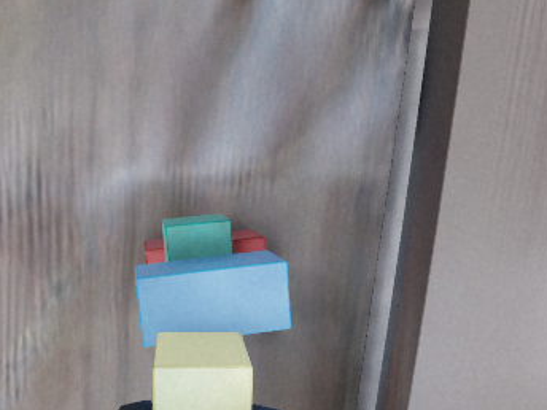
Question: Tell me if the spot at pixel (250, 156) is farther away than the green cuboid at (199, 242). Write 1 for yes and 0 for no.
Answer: 1

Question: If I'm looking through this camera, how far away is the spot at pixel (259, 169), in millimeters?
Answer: 286 millimeters.

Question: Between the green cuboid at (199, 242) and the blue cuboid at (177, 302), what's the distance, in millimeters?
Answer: Best guess: 36 millimeters.

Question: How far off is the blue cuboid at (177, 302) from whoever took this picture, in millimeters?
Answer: Depth: 192 millimeters.

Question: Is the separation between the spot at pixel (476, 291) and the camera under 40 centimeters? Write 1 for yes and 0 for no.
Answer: 1

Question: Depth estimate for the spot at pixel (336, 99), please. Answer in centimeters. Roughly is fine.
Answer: 29 centimeters from the camera.

